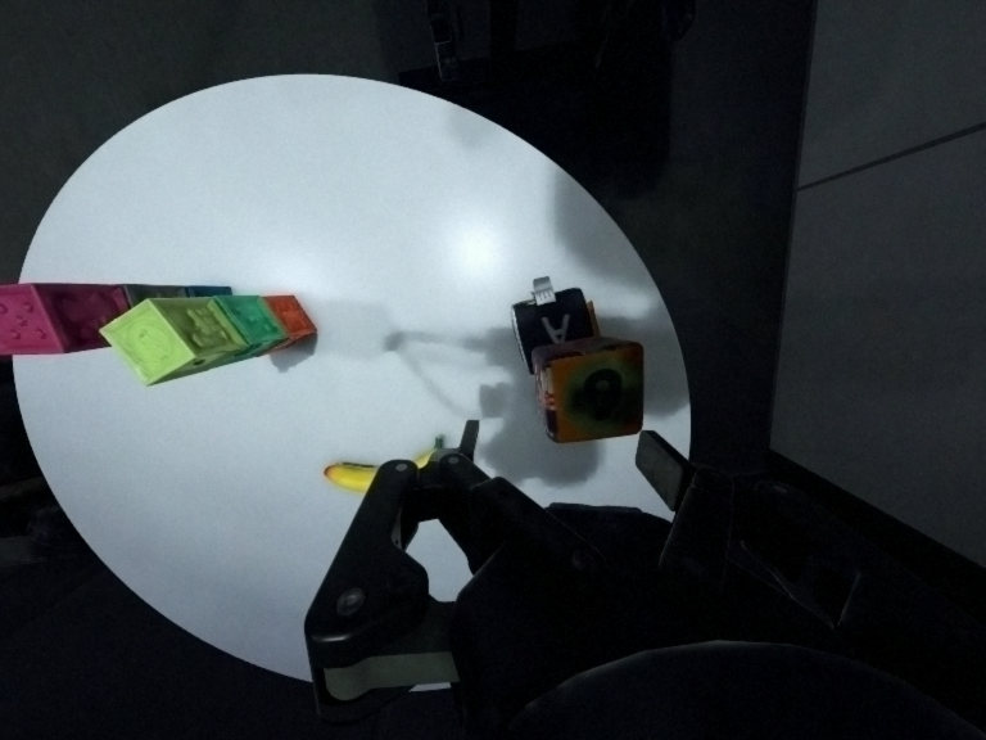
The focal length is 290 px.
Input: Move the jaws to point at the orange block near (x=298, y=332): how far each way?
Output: 27.8 cm to the left and 3.0 cm up
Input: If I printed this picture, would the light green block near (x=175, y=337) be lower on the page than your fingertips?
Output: no
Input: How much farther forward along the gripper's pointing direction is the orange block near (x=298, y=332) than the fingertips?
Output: 19.0 cm
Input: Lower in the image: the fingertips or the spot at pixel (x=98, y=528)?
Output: the spot at pixel (x=98, y=528)
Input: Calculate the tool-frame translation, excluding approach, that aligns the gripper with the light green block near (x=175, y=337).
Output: 28.7 cm to the left and 4.3 cm up
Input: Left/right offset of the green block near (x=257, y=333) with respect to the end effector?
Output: 28.2 cm to the left
